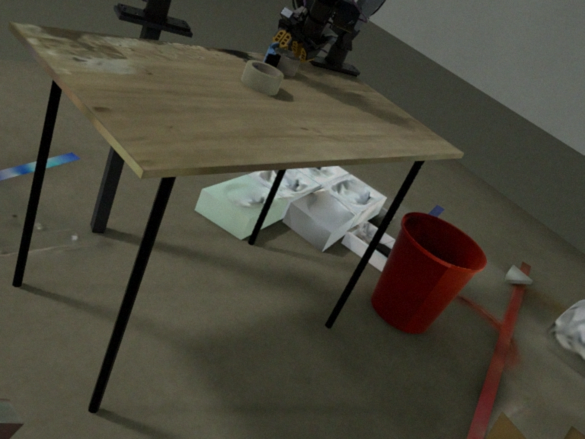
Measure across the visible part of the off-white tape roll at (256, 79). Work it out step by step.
Physical span ≈ 10.0 cm
Opposite edges: (243, 70), (280, 84)
Span in pixels = sqrt((280 - 243)^2 + (84 - 70)^2) = 40 px
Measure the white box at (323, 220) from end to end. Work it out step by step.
Physical span ≈ 26.2 cm
Opposite edges: (296, 199), (342, 236)
Span in pixels = sqrt((342 - 296)^2 + (236 - 199)^2) = 59 px
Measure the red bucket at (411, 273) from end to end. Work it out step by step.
Physical span ≈ 45.3 cm
Opposite edges: (377, 313), (457, 227)
Span in pixels = sqrt((457 - 377)^2 + (313 - 227)^2) = 117 px
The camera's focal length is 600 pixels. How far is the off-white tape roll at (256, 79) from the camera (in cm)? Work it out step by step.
Distance = focal length * physical span / span in pixels = 600 * 10.0 / 40 = 150.0 cm
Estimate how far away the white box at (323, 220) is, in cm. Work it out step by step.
Distance = focal length * physical span / span in pixels = 600 * 26.2 / 59 = 266.4 cm
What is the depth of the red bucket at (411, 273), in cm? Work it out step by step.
Distance = focal length * physical span / span in pixels = 600 * 45.3 / 117 = 232.3 cm
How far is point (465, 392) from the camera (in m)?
2.083
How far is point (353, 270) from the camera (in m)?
2.461
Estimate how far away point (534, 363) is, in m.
2.404
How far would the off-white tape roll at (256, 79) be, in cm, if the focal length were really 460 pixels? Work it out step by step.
Distance = focal length * physical span / span in pixels = 460 * 10.0 / 40 = 115.0 cm
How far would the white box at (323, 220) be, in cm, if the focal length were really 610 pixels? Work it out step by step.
Distance = focal length * physical span / span in pixels = 610 * 26.2 / 59 = 270.9 cm
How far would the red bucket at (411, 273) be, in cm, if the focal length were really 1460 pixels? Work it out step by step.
Distance = focal length * physical span / span in pixels = 1460 * 45.3 / 117 = 565.3 cm
